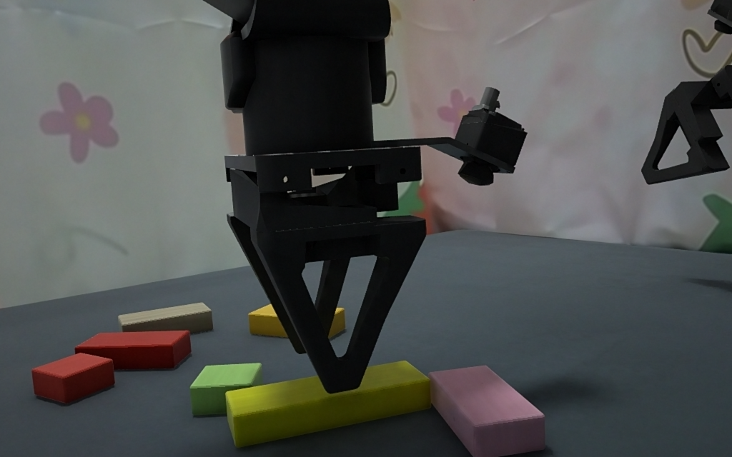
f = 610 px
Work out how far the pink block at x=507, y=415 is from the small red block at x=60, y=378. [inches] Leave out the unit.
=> 9.0
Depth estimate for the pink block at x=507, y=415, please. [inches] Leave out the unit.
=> 9.6
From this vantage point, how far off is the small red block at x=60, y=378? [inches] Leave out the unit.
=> 12.6
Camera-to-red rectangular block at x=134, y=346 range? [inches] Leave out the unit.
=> 14.5
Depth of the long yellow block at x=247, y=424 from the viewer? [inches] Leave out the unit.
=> 10.3
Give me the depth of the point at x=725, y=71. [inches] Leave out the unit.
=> 16.9
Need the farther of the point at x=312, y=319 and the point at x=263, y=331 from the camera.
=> point at x=263, y=331
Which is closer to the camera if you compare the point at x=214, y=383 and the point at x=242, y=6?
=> point at x=242, y=6
